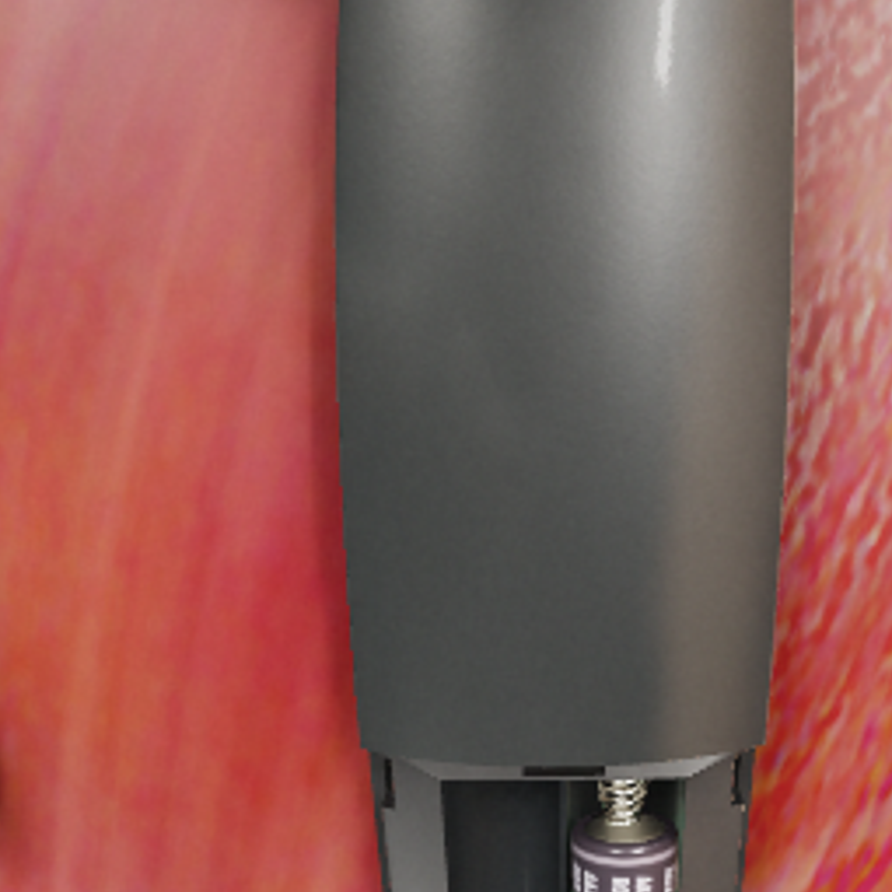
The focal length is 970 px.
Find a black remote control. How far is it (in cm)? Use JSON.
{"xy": [526, 397], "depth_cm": 7.2}
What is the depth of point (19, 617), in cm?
8.9
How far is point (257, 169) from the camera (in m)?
0.08
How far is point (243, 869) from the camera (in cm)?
9.8
